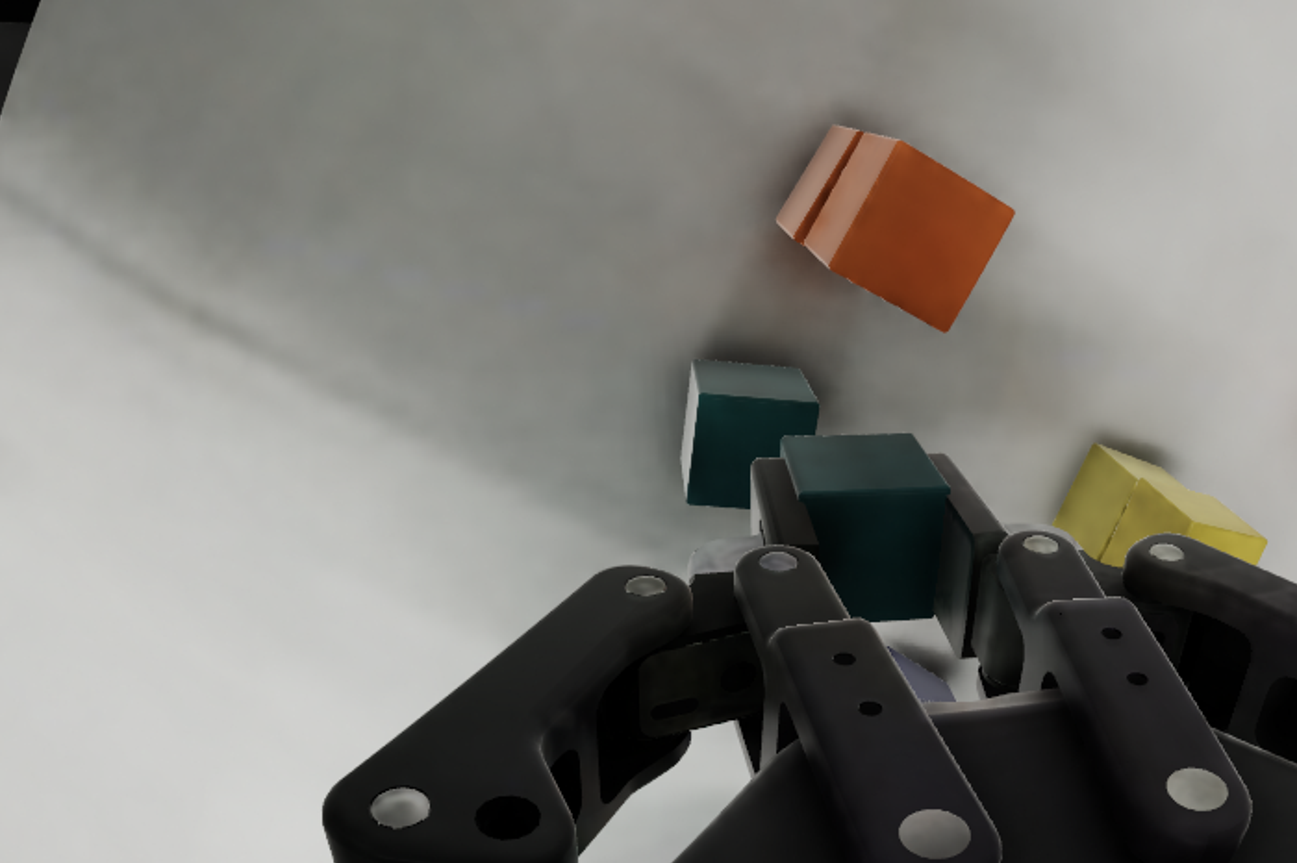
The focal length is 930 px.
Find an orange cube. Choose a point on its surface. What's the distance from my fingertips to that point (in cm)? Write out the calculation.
Where the fingertips would meet: pixel (847, 503), depth: about 16.7 cm
Orange cube: pixel (884, 202), depth: about 15.4 cm
Forward = object depth - fingertip depth = 15.4 - 16.7 = -1.3 cm
Right of the fingertips: about 0.3 cm
Down from the fingertips: about -5.4 cm
Distance = sqrt(forward^2 + right^2 + down^2) = sqrt((-1.3)^2 + 0.3^2 + (-5.4)^2) = 5.6 cm
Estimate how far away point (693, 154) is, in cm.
20.3
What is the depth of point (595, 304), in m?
0.211
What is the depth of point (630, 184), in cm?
20.5
